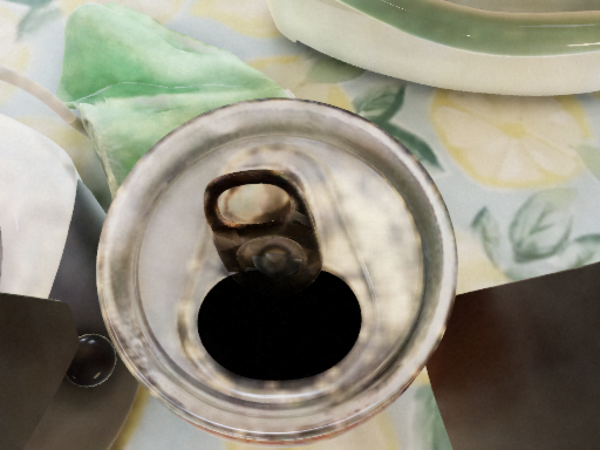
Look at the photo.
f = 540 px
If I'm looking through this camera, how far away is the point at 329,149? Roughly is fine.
9 cm
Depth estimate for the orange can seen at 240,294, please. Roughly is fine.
10 cm
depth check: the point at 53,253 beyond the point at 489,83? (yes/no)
No
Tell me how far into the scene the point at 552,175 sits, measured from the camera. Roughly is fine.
26 cm
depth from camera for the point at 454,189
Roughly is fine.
25 cm
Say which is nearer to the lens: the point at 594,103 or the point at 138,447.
The point at 138,447
